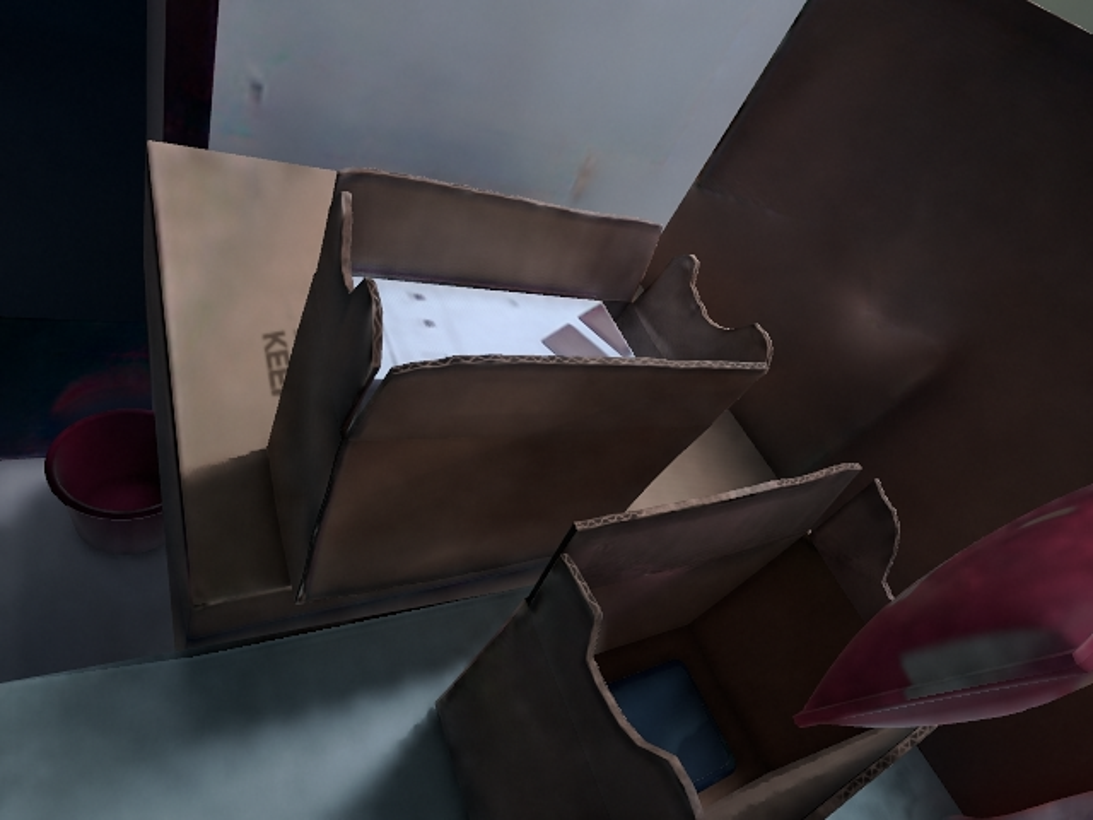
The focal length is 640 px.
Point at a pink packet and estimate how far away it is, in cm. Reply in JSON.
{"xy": [928, 656], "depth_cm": 17.3}
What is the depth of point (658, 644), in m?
0.470
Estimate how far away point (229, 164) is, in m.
0.585
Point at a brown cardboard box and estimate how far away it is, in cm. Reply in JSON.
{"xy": [467, 462], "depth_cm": 30.6}
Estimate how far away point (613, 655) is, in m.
0.449
